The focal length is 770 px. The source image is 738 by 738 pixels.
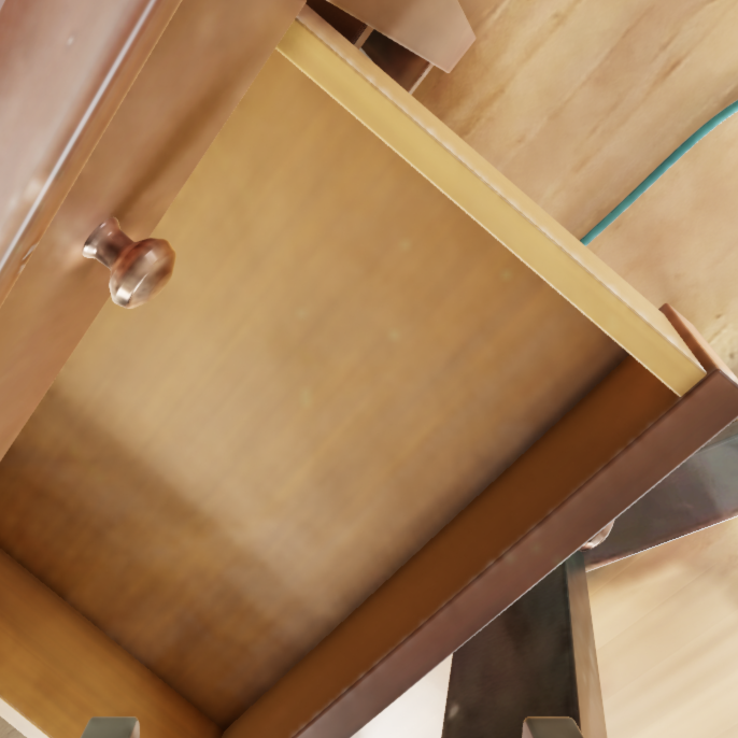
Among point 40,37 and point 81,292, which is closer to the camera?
point 40,37

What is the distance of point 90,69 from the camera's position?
111mm

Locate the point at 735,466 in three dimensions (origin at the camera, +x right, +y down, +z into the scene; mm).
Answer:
(319, 86, 695)

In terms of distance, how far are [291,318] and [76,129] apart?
25.9 cm

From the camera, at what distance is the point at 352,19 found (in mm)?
352

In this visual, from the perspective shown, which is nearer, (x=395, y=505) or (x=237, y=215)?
(x=237, y=215)

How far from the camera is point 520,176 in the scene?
76.8 centimetres

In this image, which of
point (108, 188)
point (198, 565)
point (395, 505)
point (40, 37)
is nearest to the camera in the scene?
point (40, 37)

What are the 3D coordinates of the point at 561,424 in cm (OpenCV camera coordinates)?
(8.7, 2.6, 35.9)

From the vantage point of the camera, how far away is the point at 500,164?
76.7 cm

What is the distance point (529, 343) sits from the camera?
0.357 meters

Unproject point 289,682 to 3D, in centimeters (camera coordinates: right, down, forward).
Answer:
(-4.4, 17.3, 42.1)

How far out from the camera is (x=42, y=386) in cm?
30.2

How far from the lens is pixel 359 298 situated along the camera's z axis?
0.364 meters

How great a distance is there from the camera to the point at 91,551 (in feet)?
1.437

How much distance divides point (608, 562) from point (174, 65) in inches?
26.26

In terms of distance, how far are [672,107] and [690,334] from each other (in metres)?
0.494

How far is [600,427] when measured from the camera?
0.317 m

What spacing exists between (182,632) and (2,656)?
0.319 ft

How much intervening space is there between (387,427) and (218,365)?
9.1cm

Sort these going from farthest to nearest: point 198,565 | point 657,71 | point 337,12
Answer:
point 657,71 → point 198,565 → point 337,12

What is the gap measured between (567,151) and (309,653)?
53.7cm

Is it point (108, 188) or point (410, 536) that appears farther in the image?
point (410, 536)
